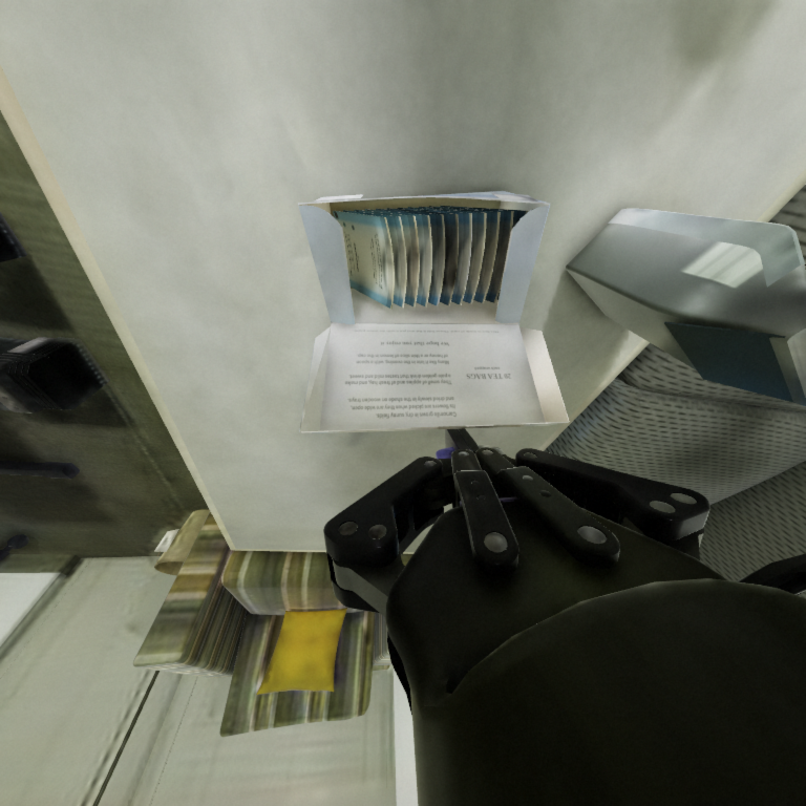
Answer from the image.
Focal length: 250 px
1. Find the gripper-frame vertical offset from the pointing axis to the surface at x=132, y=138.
up: 190 millimetres
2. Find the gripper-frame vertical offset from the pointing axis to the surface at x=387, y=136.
up: 196 millimetres
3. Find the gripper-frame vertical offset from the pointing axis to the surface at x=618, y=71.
up: 226 millimetres
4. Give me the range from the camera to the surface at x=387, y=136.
168 millimetres
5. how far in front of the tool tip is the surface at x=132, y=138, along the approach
56 millimetres
